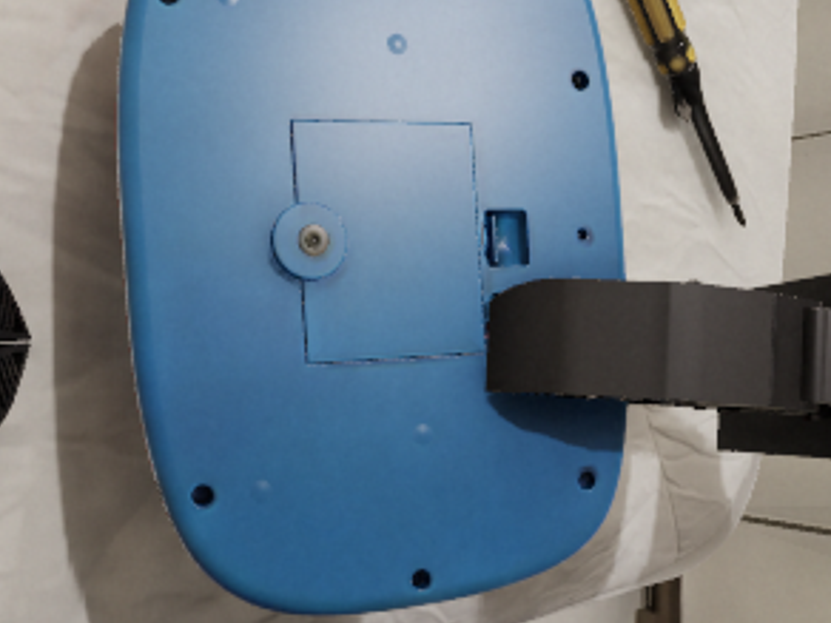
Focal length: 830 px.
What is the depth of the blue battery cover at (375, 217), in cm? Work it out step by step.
Physical span ~ 5.5 cm
Edges: (369, 123), (384, 357)
Span in pixels = sqrt((384 - 369)**2 + (357 - 123)**2) = 234 px
Depth = focal length * physical span / span in pixels = 830 * 5.5 / 234 = 19.5 cm
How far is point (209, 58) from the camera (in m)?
0.185
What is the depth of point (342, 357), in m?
0.193
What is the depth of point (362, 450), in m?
0.195
